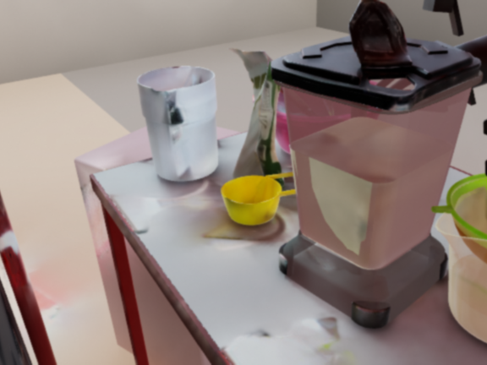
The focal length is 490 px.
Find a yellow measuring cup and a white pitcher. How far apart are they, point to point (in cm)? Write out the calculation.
Yellow measuring cup: at (264, 194), depth ≈ 72.7 cm
White pitcher: at (186, 118), depth ≈ 74.4 cm
Offset in the image plane ≈ 16.4 cm
Depth offset = 74.4 - 72.7 = 1.7 cm
Straight-line distance = √(offset in the image plane² + depth offset²) = √(16.4² + 1.7²) = 16.5 cm
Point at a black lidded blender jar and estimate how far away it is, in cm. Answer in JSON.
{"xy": [356, 172], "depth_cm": 45.2}
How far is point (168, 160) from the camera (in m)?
0.783
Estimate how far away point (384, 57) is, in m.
0.436
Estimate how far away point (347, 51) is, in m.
0.483
